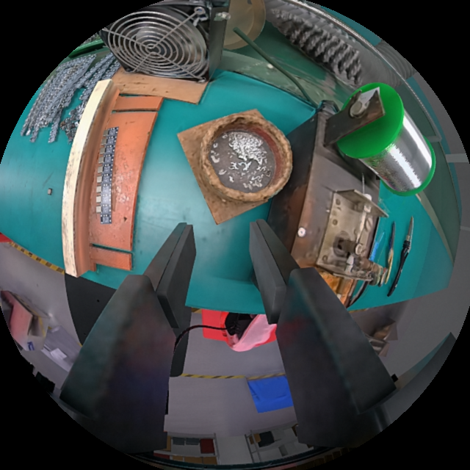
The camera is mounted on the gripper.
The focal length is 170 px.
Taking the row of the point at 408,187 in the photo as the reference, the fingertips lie below it.
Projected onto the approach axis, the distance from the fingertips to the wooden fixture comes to 2.5 inches.
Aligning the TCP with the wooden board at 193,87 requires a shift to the left.
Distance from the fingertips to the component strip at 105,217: 5.6 inches.
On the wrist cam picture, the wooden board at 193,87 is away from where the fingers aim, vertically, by 5.2 inches up.
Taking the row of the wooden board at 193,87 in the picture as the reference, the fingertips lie below it.
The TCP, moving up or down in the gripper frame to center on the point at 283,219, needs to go 0.5 inches down.
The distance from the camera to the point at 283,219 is 5.8 inches.
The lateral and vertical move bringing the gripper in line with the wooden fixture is 5.7 inches left and 1.6 inches up.
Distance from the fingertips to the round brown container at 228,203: 3.6 inches.
